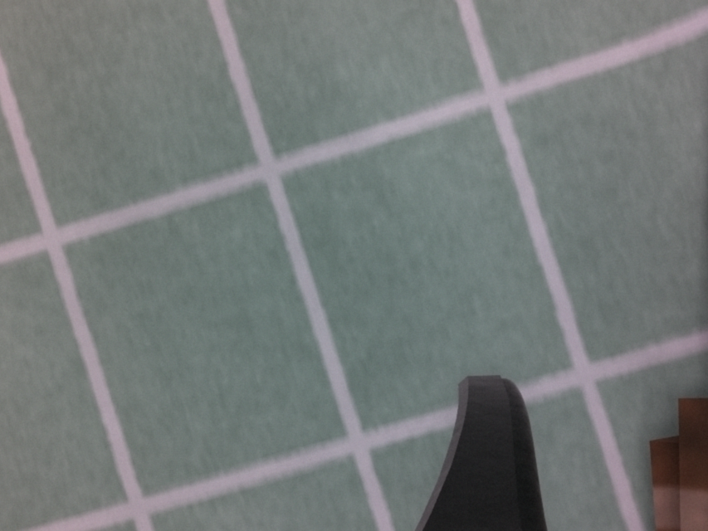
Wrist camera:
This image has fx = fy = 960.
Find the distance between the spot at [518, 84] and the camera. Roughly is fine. The depth is 16 cm.
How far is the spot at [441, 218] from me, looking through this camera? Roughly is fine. Its depth is about 16 cm.
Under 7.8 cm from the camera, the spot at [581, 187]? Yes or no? No.
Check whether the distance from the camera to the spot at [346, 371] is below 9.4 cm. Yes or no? No.
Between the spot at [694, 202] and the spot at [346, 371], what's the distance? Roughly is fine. Close to 6 cm.
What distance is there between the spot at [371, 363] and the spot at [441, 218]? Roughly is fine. That's roughly 3 cm.
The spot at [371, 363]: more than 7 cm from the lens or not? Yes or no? Yes.
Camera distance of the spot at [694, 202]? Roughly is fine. Somewhere near 15 cm.
